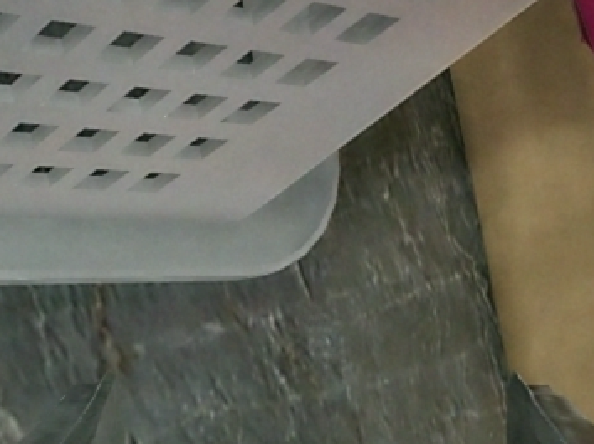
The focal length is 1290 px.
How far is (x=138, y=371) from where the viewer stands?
234mm

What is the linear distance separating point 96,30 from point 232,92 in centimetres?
3.3

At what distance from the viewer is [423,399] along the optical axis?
28.0cm

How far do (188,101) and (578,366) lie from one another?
0.104 meters

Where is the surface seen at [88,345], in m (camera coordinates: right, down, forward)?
(-0.037, 0.022, 0.229)

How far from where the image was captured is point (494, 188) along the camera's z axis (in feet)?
1.000

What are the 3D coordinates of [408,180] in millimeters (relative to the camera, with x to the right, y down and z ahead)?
(26, -10, 297)

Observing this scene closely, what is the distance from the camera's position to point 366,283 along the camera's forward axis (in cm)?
27.9

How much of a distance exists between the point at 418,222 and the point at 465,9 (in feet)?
0.369

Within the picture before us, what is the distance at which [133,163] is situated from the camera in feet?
0.702

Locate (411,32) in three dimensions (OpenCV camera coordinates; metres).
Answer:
(0.017, -0.028, 0.191)

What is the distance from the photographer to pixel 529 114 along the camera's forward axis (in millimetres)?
298

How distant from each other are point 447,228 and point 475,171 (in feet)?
0.058

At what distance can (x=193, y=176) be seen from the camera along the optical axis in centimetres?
22.7

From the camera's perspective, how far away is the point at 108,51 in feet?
0.583

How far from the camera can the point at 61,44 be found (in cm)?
17.3
